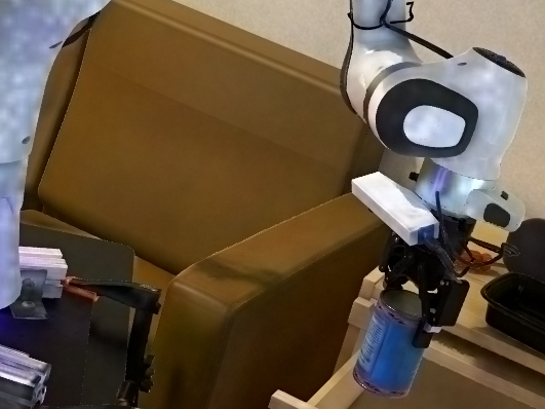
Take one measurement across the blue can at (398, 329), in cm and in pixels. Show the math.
Physical size: about 13.4 cm
Edges: (376, 395), (412, 291)
Apparent size = sqrt((412 - 376)^2 + (395 - 291)^2) = 110 px
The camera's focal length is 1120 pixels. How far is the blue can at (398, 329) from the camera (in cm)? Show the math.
Distance from the camera = focal length * physical size / apparent size = 1120 * 13.4 / 110 = 136.4 cm
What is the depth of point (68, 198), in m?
2.115
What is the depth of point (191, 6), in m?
2.163
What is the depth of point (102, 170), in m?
2.088
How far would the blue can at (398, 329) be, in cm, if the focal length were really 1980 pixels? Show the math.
Distance from the camera = focal length * physical size / apparent size = 1980 * 13.4 / 110 = 241.2 cm
